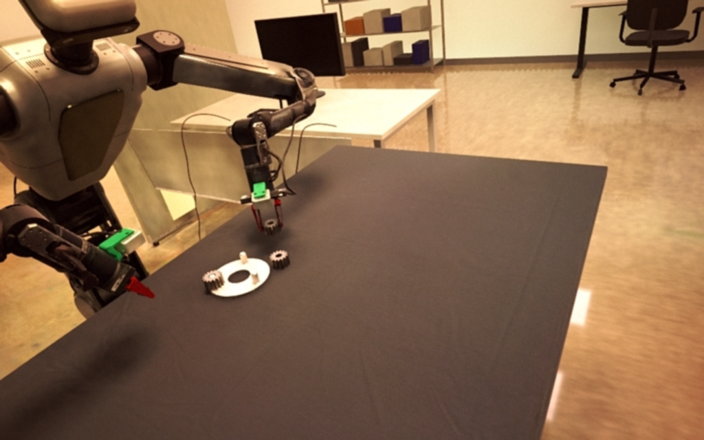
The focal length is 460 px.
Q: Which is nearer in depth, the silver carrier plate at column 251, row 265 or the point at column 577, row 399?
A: The silver carrier plate at column 251, row 265.
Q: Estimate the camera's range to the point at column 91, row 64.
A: Roughly 0.921 meters.
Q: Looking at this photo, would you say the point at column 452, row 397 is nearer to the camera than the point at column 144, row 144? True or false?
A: True.
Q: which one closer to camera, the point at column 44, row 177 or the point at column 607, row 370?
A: The point at column 44, row 177.
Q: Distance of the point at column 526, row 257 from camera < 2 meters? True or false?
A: True.
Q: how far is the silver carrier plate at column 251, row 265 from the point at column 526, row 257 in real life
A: Roughly 0.601 meters.
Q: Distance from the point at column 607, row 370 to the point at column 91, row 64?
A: Roughly 1.915 meters.
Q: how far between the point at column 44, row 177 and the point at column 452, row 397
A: Roughly 0.949 meters.
